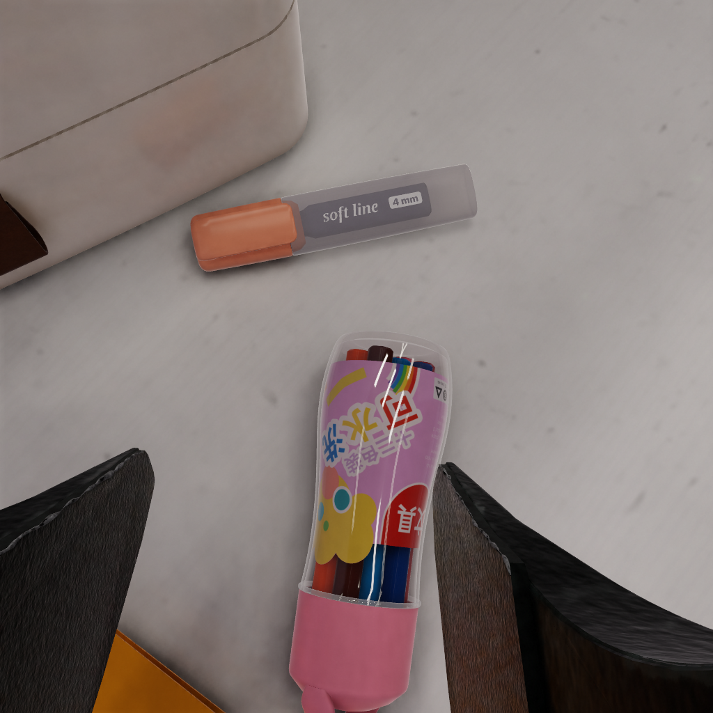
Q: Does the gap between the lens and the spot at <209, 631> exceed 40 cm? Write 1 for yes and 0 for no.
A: 0
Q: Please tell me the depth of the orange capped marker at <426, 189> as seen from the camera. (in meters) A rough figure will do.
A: approx. 0.29 m
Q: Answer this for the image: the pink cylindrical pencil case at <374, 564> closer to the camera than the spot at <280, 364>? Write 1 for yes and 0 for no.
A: 1
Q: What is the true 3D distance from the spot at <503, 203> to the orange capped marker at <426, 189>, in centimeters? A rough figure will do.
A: approx. 4 cm
